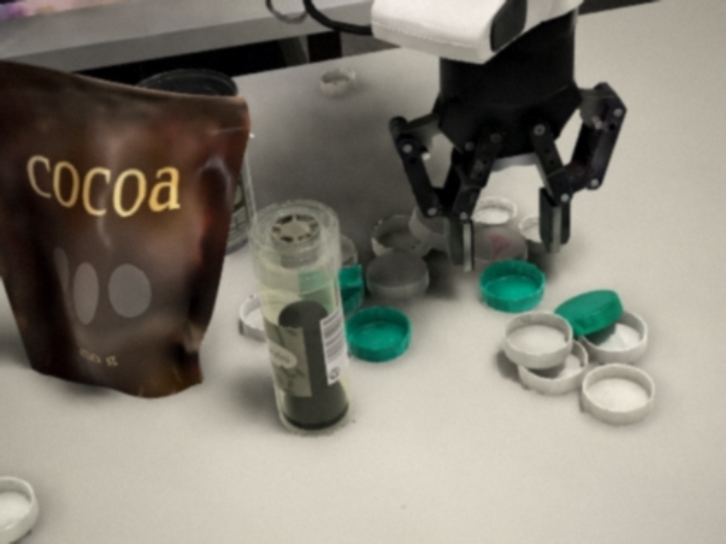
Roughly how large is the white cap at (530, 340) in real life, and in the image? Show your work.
Real size ~ 3.9 cm
Edges: (503, 340), (572, 340)
Size in pixels = 572 - 503 = 69 px
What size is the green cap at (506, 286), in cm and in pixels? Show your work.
Real size ~ 4.0 cm
Edges: (479, 286), (544, 286)
Size in pixels = 544 - 479 = 65 px
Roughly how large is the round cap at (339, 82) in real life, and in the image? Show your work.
Real size ~ 2.7 cm
Edges: (320, 82), (354, 82)
Size in pixels = 354 - 320 = 34 px
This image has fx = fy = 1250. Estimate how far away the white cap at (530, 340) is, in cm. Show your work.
Distance = focal length * real size / size in pixels = 1250 * 3.9 / 69 = 70.7 cm
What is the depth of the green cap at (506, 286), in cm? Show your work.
Distance = focal length * real size / size in pixels = 1250 * 4.0 / 65 = 76.9 cm
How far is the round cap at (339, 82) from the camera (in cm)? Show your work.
Distance = focal length * real size / size in pixels = 1250 * 2.7 / 34 = 99.3 cm
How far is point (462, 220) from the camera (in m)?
0.737
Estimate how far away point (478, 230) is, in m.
0.845
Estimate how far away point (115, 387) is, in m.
0.746
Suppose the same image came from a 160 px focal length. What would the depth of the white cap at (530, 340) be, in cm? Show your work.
Distance = focal length * real size / size in pixels = 160 * 3.9 / 69 = 9.0 cm
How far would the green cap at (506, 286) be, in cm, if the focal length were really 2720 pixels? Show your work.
Distance = focal length * real size / size in pixels = 2720 * 4.0 / 65 = 167.4 cm
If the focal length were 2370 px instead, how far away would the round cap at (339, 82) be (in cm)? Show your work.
Distance = focal length * real size / size in pixels = 2370 * 2.7 / 34 = 188.2 cm
